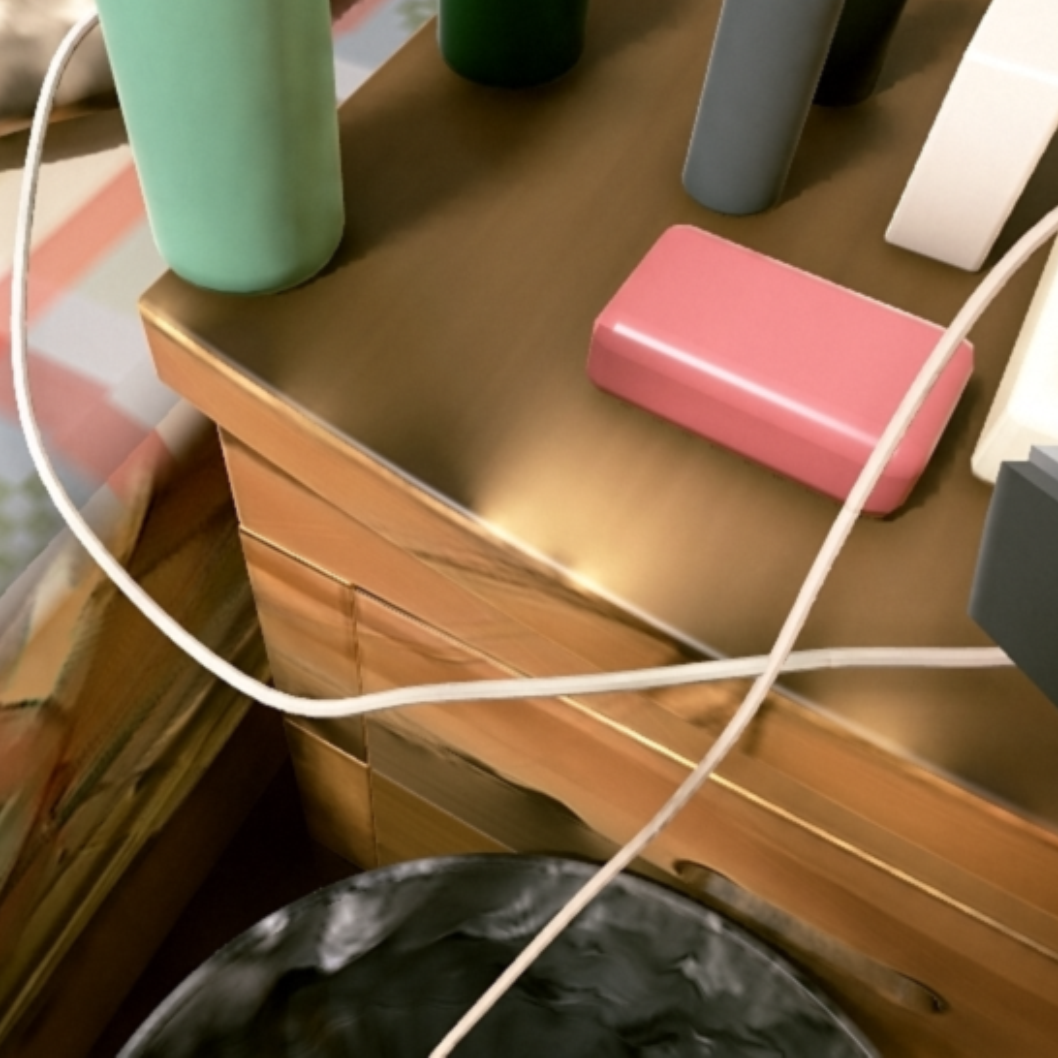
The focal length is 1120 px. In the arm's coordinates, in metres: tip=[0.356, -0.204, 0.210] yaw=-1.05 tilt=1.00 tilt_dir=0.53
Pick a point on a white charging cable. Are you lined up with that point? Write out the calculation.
White charging cable: pixel (735, 667)
Where the gripper would land if it went straight down: below the picture
Gap right in the picture: about 0.062 m
Gap up in the picture: about 0.056 m
Picture right, in the arm's axes = (cos(yaw), sin(yaw)) = (cos(-1.05), sin(-1.05)) = (0.498, -0.867)
Picture up, in the arm's axes = (-sin(yaw), cos(yaw)) = (0.867, 0.498)
Move = gap right * picture right + gap up * picture up = 0.062 * (0.498, -0.867) + 0.056 * (0.867, 0.498) = (0.079, -0.026) m
New position = tip + move = (0.356, -0.204) + (0.079, -0.026) = (0.435, -0.230) m
Distance to move = sqrt(0.079^2 + (-0.026)^2) = 0.083 m
Lined up (within 0.02 m)? 0.083 >= 0.02, so no
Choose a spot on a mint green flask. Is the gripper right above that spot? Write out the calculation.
Mint green flask: pixel (235, 167)
Where the gripper would land if it went straight down: below the picture
Gap right in the picture: about -0.044 m
Gap up in the picture: about 0.163 m
Picture right, in the arm's axes = (cos(yaw), sin(yaw)) = (cos(-1.05), sin(-1.05)) = (0.498, -0.867)
Picture up, in the arm's axes = (-sin(yaw), cos(yaw)) = (0.867, 0.498)
Move = gap right * picture right + gap up * picture up = -0.044 * (0.498, -0.867) + 0.163 * (0.867, 0.498) = (0.119, 0.119) m
New position = tip + move = (0.356, -0.204) + (0.119, 0.119) = (0.475, -0.085) m
Distance to move = sqrt(0.119^2 + 0.119^2) = 0.168 m
Lined up (within 0.02 m)? 0.168 >= 0.02, so no
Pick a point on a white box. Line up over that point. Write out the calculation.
White box: pixel (993, 123)
Where the gripper would land if it went straight down: below the picture
Gap right in the picture: about 0.132 m
Gap up in the picture: about 0.180 m
Picture right, in the arm's axes = (cos(yaw), sin(yaw)) = (cos(-1.05), sin(-1.05)) = (0.498, -0.867)
Picture up, in the arm's axes = (-sin(yaw), cos(yaw)) = (0.867, 0.498)
Move = gap right * picture right + gap up * picture up = 0.132 * (0.498, -0.867) + 0.180 * (0.867, 0.498) = (0.222, -0.025) m
New position = tip + move = (0.356, -0.204) + (0.222, -0.025) = (0.578, -0.229) m
Distance to move = sqrt(0.222^2 + (-0.025)^2) = 0.223 m
Lined up before the move (within 0.02 m)? 0.223 >= 0.02, so no
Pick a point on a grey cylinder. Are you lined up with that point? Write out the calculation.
Grey cylinder: pixel (762, 123)
Where the gripper would land if it went straight down: below the picture
Gap right in the picture: about 0.085 m
Gap up in the picture: about 0.196 m
Picture right, in the arm's axes = (cos(yaw), sin(yaw)) = (cos(-1.05), sin(-1.05)) = (0.498, -0.867)
Picture up, in the arm's axes = (-sin(yaw), cos(yaw)) = (0.867, 0.498)
Move = gap right * picture right + gap up * picture up = 0.085 * (0.498, -0.867) + 0.196 * (0.867, 0.498) = (0.212, 0.024) m
New position = tip + move = (0.356, -0.204) + (0.212, 0.024) = (0.568, -0.180) m
Distance to move = sqrt(0.212^2 + 0.024^2) = 0.213 m
Lined up (within 0.02 m)? 0.213 >= 0.02, so no
